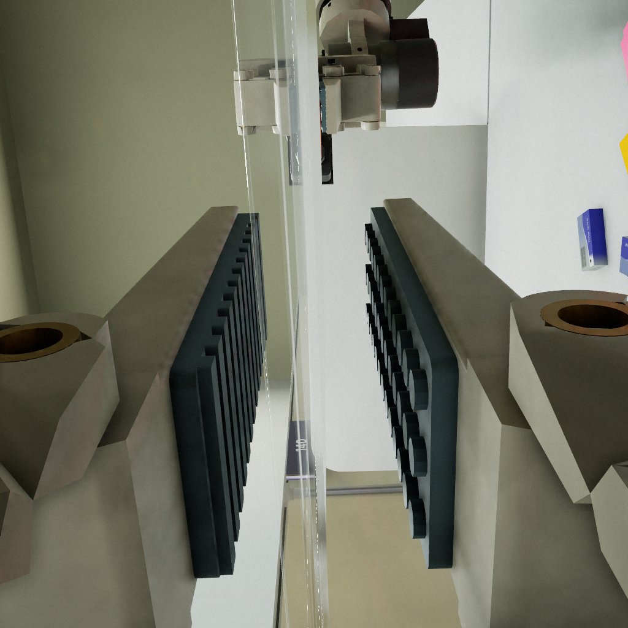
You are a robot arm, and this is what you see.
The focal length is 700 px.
Is the clear organizer lid seen at x=289, y=350 less than 4.7cm away from where the picture was taken?
no

Is the point at x=391, y=80 less than 100cm away from where the picture was taken?
yes

Is the small blue box seen at x=592, y=235 less than 90cm away from where the picture was taken?
yes

